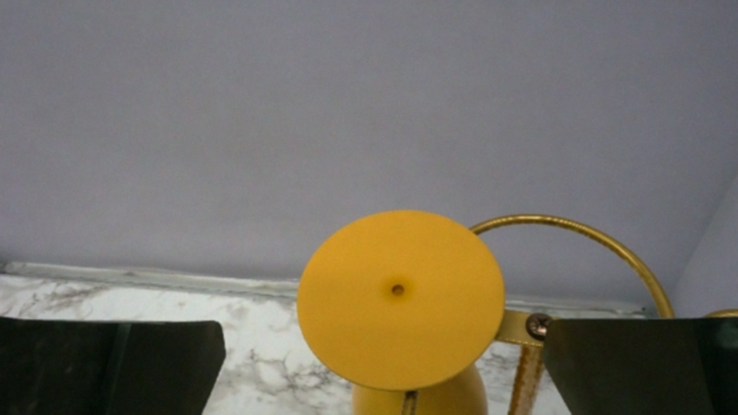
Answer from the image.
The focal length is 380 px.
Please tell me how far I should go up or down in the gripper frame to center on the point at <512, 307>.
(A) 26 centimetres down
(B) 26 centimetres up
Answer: A
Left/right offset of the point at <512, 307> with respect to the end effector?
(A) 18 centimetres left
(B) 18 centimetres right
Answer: B
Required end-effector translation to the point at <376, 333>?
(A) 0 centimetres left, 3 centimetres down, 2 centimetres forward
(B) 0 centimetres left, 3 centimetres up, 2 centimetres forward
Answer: A
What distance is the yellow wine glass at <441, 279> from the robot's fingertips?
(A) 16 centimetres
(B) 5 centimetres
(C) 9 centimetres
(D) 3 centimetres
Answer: B
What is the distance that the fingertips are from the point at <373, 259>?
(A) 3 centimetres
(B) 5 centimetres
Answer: B
